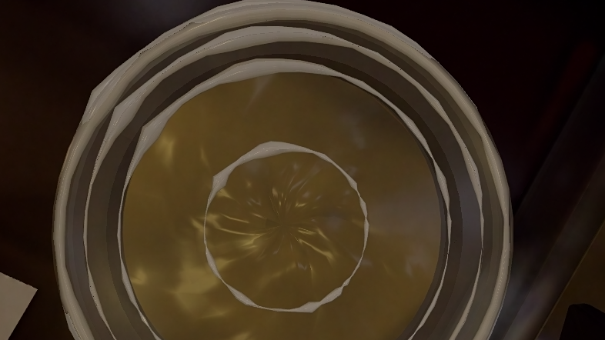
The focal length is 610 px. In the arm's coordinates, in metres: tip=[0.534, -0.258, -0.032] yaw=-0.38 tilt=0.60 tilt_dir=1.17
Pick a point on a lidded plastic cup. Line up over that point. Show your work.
Lidded plastic cup: at (265, 4)
Going straight down, the gripper lands at: (280, 333)
Error right in the picture ~ -0.002 m
Error up in the picture ~ 0.062 m
Picture right, in the arm's axes = (cos(yaw), sin(yaw)) = (cos(-0.38), sin(-0.38)) = (0.929, -0.371)
Picture up, in the arm's axes = (-sin(yaw), cos(yaw)) = (0.371, 0.929)
Move = error right * picture right + error up * picture up = -0.002 * (0.929, -0.371) + 0.062 * (0.371, 0.929) = (0.021, 0.058) m
New position = tip + move = (0.534, -0.258) + (0.021, 0.058) = (0.555, -0.200) m
Length of the move = sqrt(0.021**2 + 0.058**2) = 0.062 m
Already lined up (within 0.02 m)? 0.062 >= 0.02, so no
